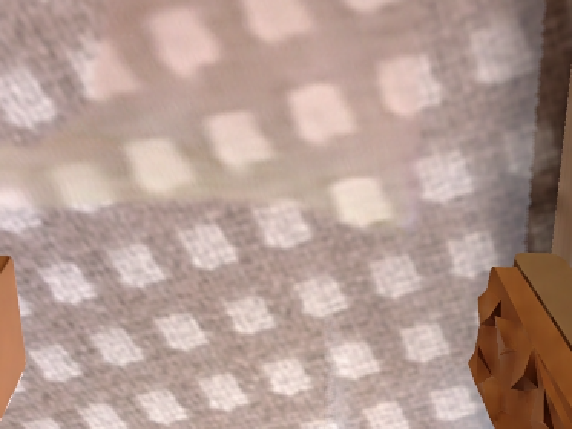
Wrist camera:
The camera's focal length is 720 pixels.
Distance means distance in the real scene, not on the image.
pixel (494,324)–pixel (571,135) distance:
9.9 centimeters.
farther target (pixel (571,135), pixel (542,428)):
Pixel (571,135).
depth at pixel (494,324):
6.2 centimeters.
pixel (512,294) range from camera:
6.0 centimeters.
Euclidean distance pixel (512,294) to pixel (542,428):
1.2 centimeters.
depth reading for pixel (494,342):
6.4 centimeters.
